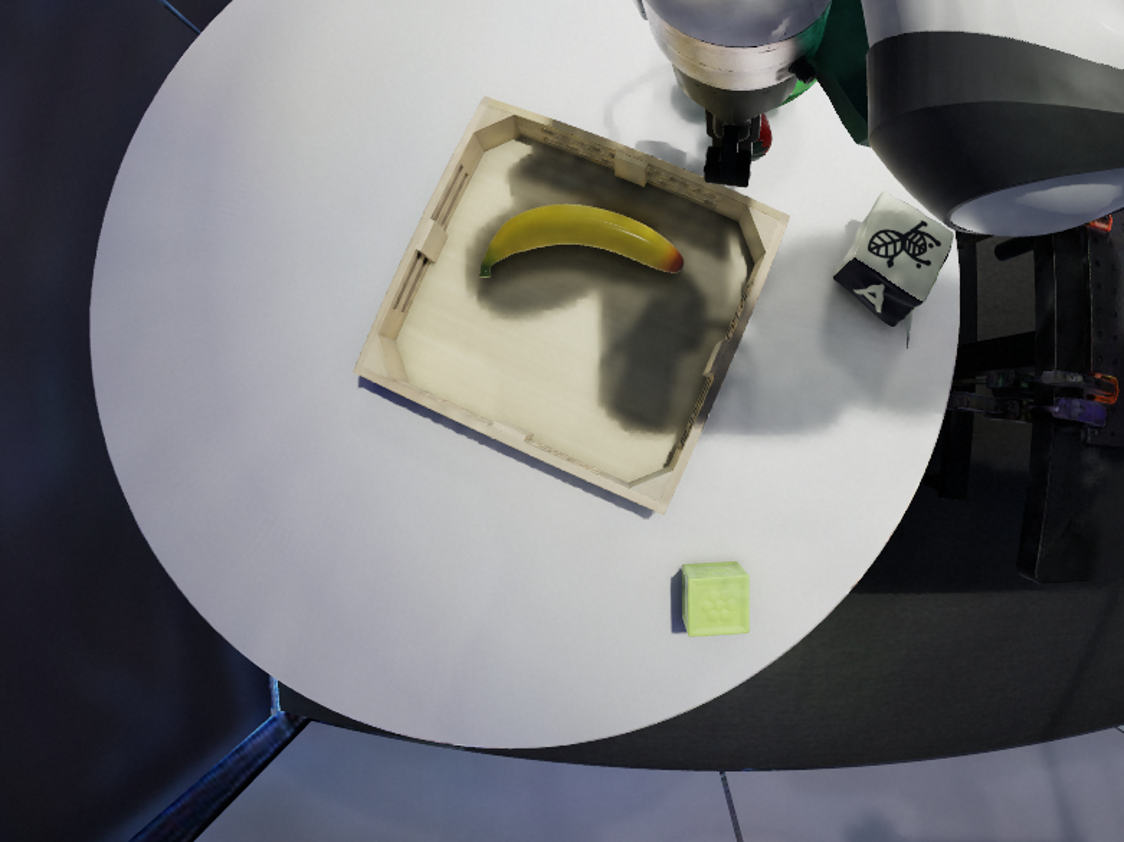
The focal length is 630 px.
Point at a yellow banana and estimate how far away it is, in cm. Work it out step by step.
Pixel: (567, 226)
Opposite edges: (491, 241), (664, 237)
Apparent span = √((664 − 491)² + (241 − 237)²) = 173 px
True span ≈ 15.5 cm
Distance = focal length × true span ÷ apparent span = 630 × 15.5 ÷ 173 = 56.4 cm
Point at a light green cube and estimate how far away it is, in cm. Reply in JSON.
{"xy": [718, 592], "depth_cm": 51.8}
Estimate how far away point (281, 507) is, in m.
0.594
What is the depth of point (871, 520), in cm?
56.3
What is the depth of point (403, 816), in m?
1.026
